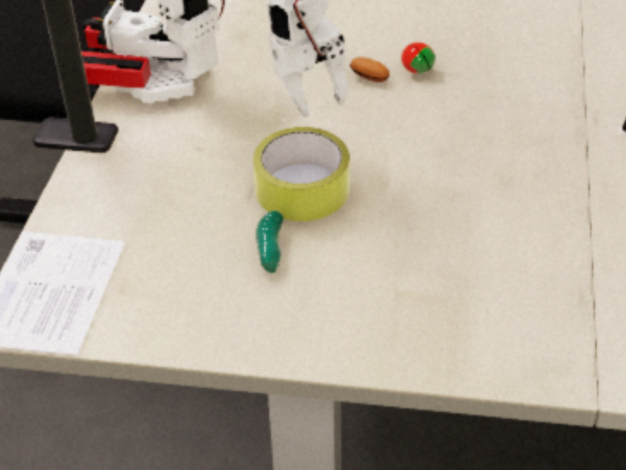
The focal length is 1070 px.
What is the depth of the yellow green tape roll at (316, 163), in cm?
107.0
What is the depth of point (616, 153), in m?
1.192
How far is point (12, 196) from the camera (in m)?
2.151
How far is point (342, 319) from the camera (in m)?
0.990
